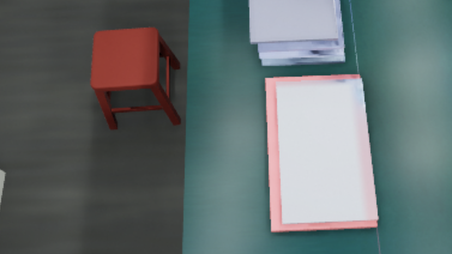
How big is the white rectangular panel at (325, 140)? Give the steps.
Physical span ≈ 54.2 cm
Opposite edges: (323, 80), (330, 222)
Span in pixels = √((330 - 323)² + (222 - 80)²) = 142 px
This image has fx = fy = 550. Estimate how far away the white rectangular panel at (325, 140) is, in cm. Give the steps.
Distance = focal length · physical span / span in pixels = 550 · 54.2 / 142 = 209.9 cm
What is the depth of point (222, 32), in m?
2.242
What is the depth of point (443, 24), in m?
2.249
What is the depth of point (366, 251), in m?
1.882
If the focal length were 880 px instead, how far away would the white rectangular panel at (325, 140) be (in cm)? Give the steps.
Distance = focal length · physical span / span in pixels = 880 · 54.2 / 142 = 335.9 cm
